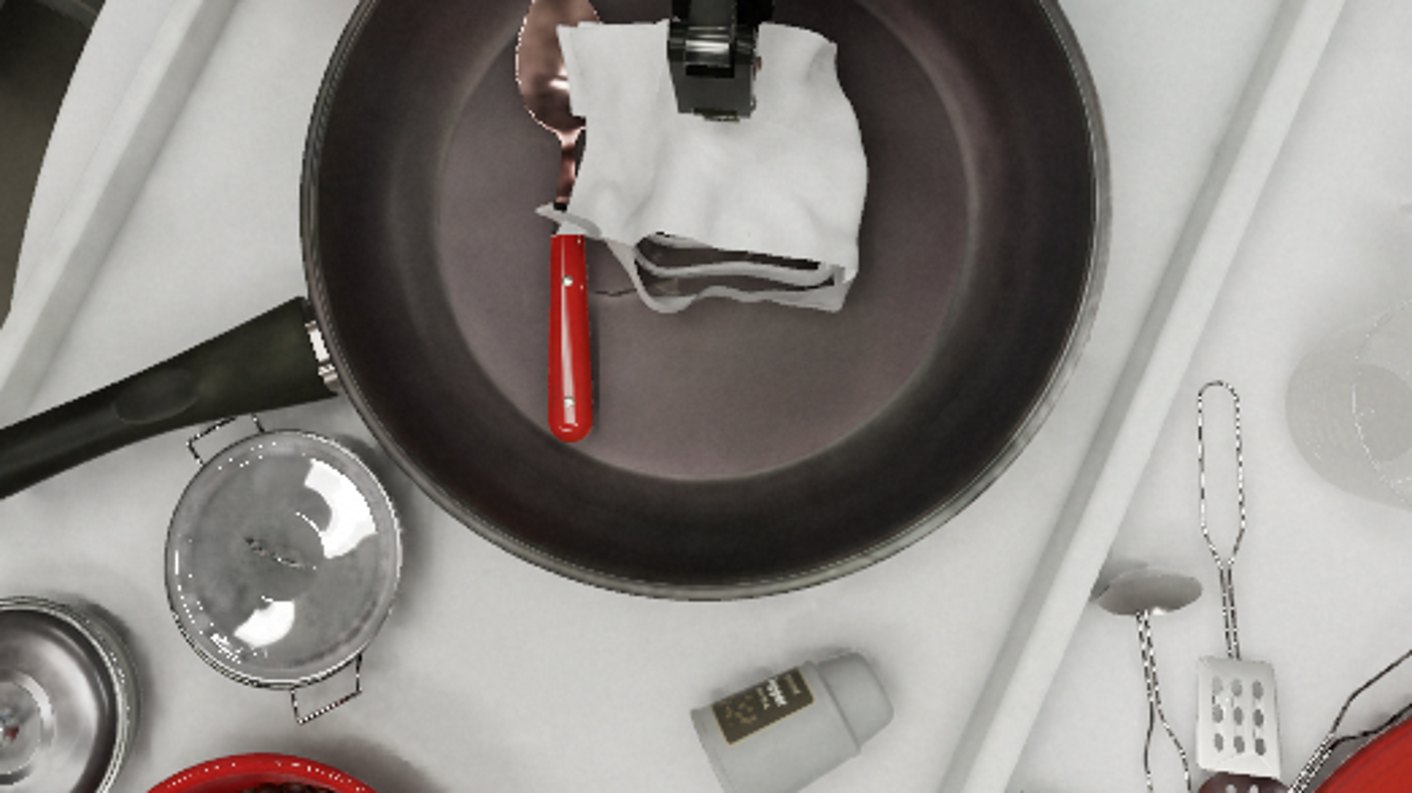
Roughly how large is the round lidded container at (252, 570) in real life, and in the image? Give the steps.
Physical size ≈ 10.0 cm
Opposite edges: (283, 428), (283, 685)
Size in pixels = 685 - 428 = 257 px
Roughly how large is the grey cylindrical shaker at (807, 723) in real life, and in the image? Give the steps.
Physical size ≈ 7.1 cm
Opposite edges: (713, 771), (882, 686)
Size in pixels = √((882 - 713)² + (771 - 686)²) = 189 px
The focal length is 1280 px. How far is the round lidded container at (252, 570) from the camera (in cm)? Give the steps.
Distance = focal length × physical size / size in pixels = 1280 × 10.0 / 257 = 49.8 cm
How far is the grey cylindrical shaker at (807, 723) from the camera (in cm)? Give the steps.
Distance = focal length × physical size / size in pixels = 1280 × 7.1 / 189 = 48.1 cm
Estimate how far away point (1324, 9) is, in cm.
49.9
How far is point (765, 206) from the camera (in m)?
0.494
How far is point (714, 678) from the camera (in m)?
0.518
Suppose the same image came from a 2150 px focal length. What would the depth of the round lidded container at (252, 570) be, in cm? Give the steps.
Distance = focal length × physical size / size in pixels = 2150 × 10.0 / 257 = 83.7 cm
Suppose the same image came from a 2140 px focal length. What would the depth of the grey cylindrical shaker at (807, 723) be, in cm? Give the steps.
Distance = focal length × physical size / size in pixels = 2140 × 7.1 / 189 = 80.4 cm
